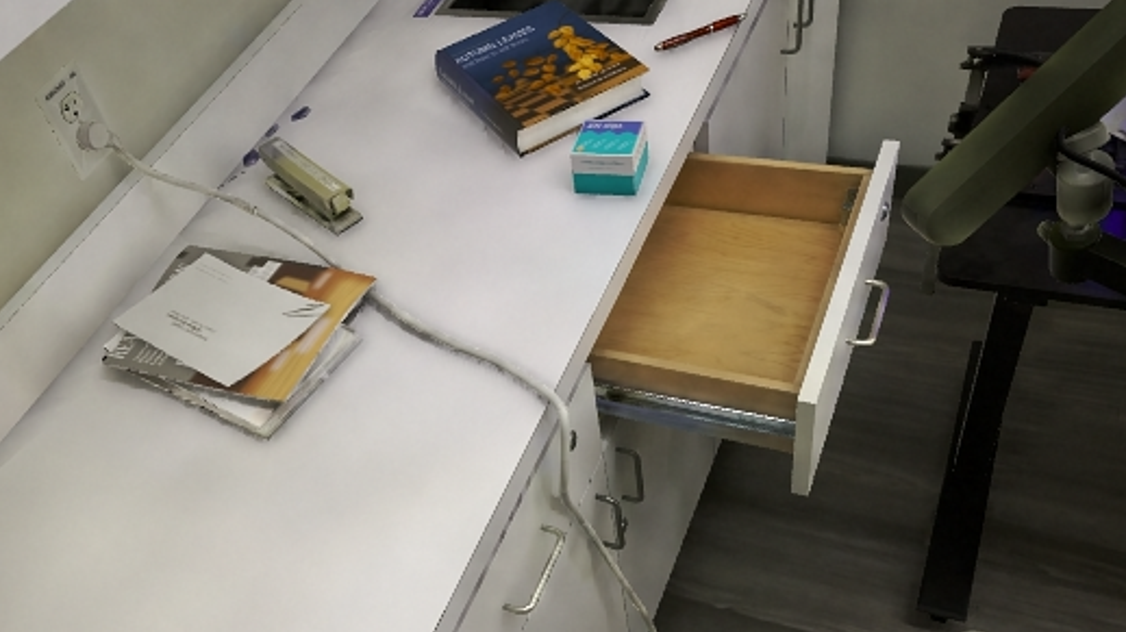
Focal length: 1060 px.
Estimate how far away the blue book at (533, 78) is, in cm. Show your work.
True size ≈ 20.4 cm
Edge pixels: (469, 109), (610, 41)
Size in pixels = √((610 − 469)² + (109 − 41)²) = 157 px
Distance from the camera = focal length × true size / size in pixels = 1060 × 20.4 / 157 = 137.7 cm
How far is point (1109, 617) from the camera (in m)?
1.691
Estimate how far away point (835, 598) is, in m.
1.810
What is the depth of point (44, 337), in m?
1.223
